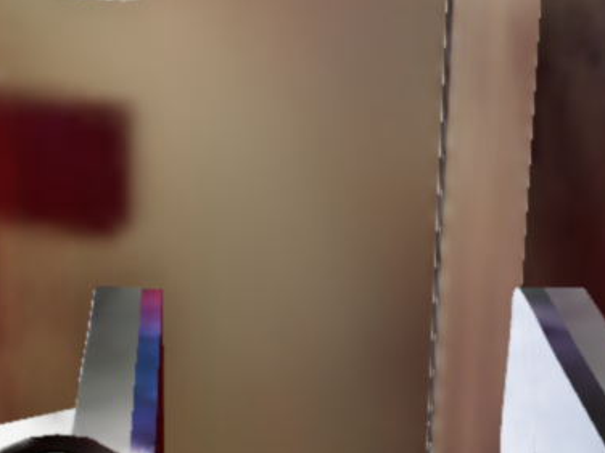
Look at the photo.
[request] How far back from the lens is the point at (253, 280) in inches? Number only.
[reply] 7.3
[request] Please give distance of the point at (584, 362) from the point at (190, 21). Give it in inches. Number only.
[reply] 2.5
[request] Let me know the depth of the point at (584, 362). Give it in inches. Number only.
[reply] 5.2
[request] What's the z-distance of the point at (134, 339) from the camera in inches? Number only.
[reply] 5.3
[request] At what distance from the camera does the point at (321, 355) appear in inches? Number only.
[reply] 7.7
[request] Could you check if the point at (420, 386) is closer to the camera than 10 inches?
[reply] yes
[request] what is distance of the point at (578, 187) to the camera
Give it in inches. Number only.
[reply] 9.0
